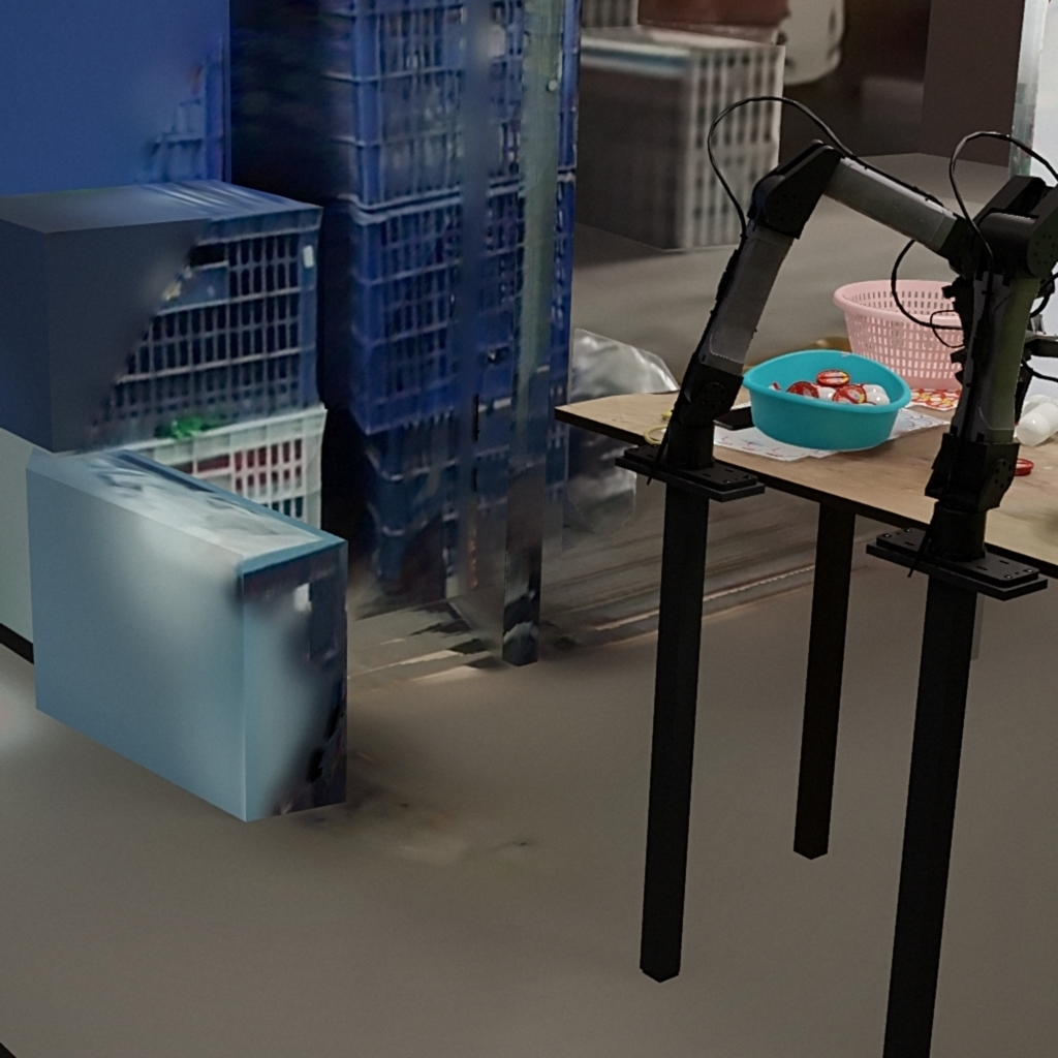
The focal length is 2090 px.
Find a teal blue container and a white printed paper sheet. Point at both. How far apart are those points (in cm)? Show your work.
Teal blue container: pixel (799, 416), depth ≈ 291.8 cm
White printed paper sheet: pixel (776, 449), depth ≈ 295.1 cm
Difference in the image plane ≈ 5.3 cm
Depth difference = 295.1 - 291.8 = 3.3 cm
Total distance = √(difference in the image plane² + depth difference²) = √(5.3² + 3.3²) = 6.2 cm
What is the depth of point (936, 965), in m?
2.643
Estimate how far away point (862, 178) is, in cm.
269.3
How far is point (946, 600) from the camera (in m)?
2.479
